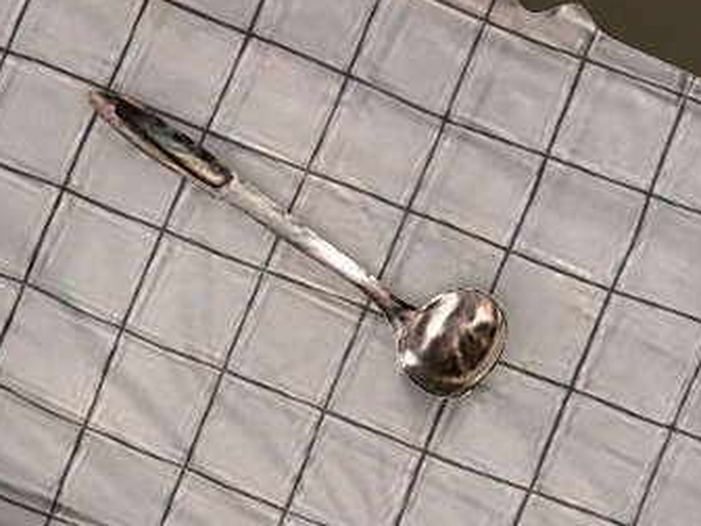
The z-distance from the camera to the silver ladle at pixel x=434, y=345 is 42.3 inches.
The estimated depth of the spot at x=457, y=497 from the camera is 42.0 inches.
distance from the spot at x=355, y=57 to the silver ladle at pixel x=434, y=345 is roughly 6.5 inches
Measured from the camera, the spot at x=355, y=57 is 43.2 inches away.
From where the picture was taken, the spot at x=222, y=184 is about 42.3 inches away.
